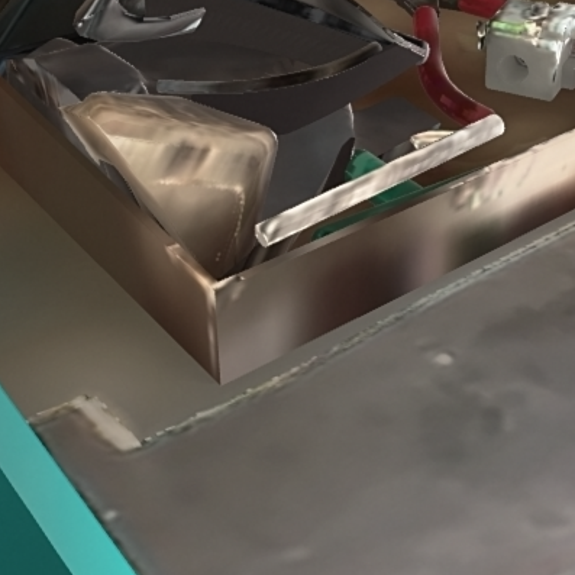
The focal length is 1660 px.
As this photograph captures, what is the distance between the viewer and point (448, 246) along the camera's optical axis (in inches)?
23.74

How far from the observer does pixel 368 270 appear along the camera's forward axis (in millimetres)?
581

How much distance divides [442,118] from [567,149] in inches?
3.47

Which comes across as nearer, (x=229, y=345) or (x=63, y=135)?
(x=229, y=345)

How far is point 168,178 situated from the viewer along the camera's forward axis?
55.2cm

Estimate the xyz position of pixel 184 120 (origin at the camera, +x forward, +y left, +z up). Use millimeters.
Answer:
(564, 35, 57)

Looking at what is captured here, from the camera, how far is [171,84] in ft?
1.983

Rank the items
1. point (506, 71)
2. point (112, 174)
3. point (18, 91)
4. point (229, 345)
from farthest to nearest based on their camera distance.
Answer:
point (506, 71) → point (18, 91) → point (112, 174) → point (229, 345)

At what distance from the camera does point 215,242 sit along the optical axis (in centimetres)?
57.3

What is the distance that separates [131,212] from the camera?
576 mm

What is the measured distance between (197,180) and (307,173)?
8.3cm

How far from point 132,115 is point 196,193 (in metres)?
0.034

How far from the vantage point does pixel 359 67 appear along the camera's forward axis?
616 mm

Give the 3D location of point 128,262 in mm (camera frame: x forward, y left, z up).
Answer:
(595, 57, 9)

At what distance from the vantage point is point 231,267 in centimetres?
58.4

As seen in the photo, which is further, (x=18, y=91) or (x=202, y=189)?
(x=18, y=91)

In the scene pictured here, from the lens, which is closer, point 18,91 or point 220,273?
point 220,273

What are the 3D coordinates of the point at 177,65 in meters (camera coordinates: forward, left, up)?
(0.670, 0.044, 0.089)

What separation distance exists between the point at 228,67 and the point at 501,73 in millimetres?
124

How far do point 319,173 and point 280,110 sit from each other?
3.3 centimetres

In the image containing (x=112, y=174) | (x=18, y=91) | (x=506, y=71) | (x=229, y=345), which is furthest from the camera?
(x=506, y=71)

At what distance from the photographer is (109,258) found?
610mm

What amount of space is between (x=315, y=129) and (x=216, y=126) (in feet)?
0.264
